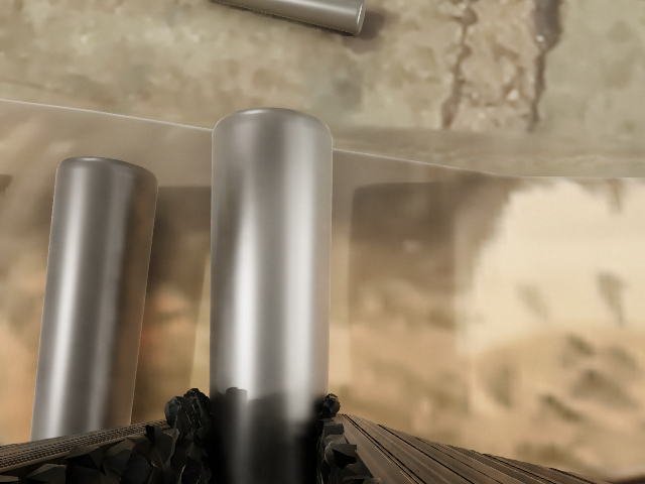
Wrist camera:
[request] How much distance separates the camera from the spot at pixel (x=550, y=362), in centimetres? Round it.
[reply] ~9 centimetres
[request] Depth reading at the spot at pixel (x=600, y=409), in centimetres? Round it.
[reply] ~9 centimetres
[request] Work out whether the spot at pixel (x=41, y=306) or the spot at pixel (x=284, y=295) is the more distant one.
[reply] The spot at pixel (x=41, y=306)
[request] Check: the spot at pixel (x=585, y=223) nearer than 3.9 centimetres to camera? Answer yes or no.
[reply] No
[request] How far does the spot at pixel (x=600, y=409) sit from the spot at pixel (x=585, y=223), in centimetres? Round it.
[reply] ~4 centimetres
[request] How much distance lies between the spot at pixel (x=550, y=362) and the spot at pixel (x=284, y=295), point to point, in centimetres? Round it.
[reply] ~6 centimetres
[request] Compute the depth of the spot at pixel (x=344, y=213) in camera coordinates. [centimetres] Round it.
[reply] ~10 centimetres
[request] In three-dimensional space, how far apart are the spot at pixel (x=344, y=213) and the spot at pixel (x=212, y=247), in centimetres? Round it.
[reply] ~4 centimetres
